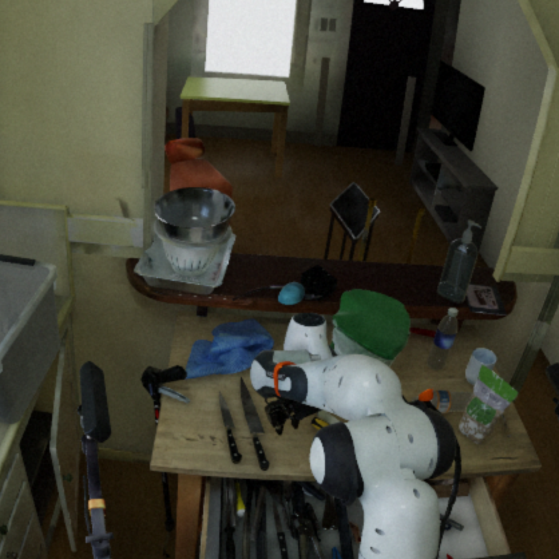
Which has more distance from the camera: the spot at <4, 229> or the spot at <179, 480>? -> the spot at <4, 229>
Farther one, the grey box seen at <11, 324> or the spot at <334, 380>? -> the grey box seen at <11, 324>
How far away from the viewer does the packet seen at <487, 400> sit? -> 1.46 m
